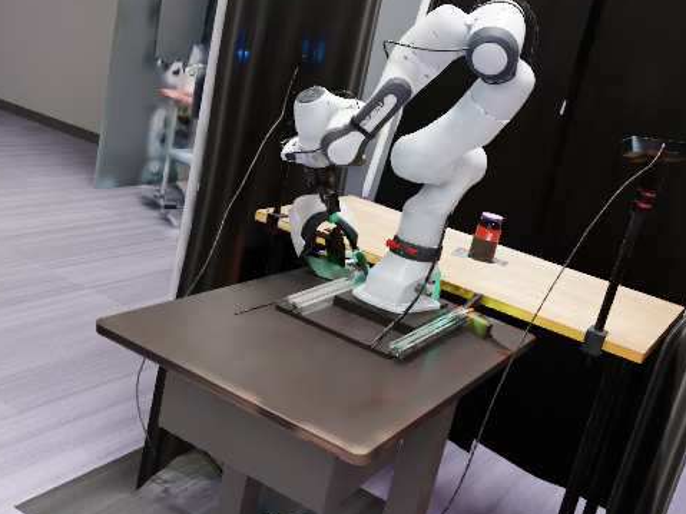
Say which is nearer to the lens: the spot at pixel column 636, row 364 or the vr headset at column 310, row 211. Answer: vr headset at column 310, row 211
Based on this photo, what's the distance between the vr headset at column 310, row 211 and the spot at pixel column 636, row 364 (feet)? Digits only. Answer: 3.9
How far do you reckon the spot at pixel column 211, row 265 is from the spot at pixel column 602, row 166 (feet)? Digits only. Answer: 4.5
